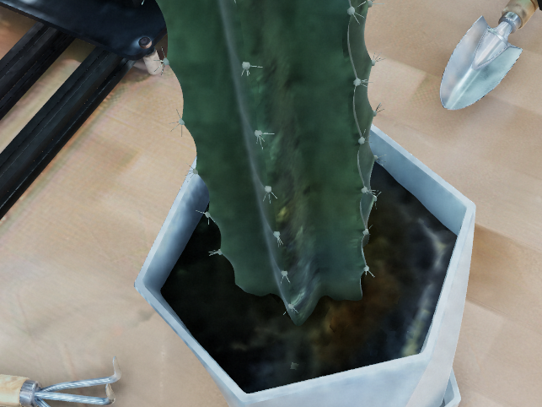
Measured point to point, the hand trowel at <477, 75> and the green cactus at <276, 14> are 35 centimetres apart.
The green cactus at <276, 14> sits 27 centimetres from the camera.
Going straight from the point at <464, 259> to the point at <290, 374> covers 9 centimetres.
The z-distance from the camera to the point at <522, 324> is 53 centimetres.
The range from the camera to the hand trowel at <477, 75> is 60 centimetres.
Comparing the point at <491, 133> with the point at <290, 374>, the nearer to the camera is the point at <290, 374>.
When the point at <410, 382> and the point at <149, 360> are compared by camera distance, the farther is the point at <149, 360>.
